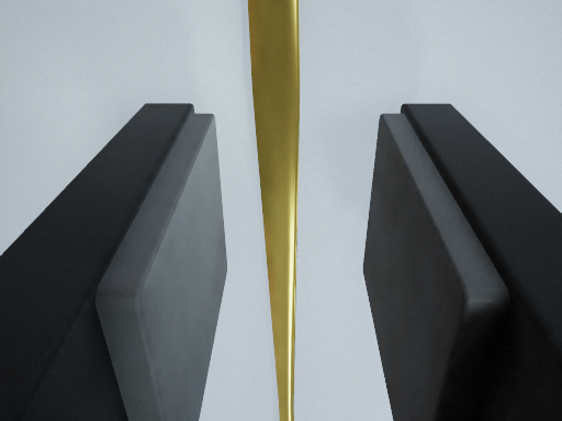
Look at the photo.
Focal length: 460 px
TCP to the gold long-handled spoon @ (276, 179) along tool axis	0.2 in.
the point at (292, 27) target offset from the jaw tips	0.0 in to the left, then 0.9 in up, then 0.3 in forward.
side offset from the jaws to the point at (261, 97)	0.2 in to the left.
tool-frame planar end effector move to the point at (287, 93)	0.1 in to the left, then 0.5 in up.
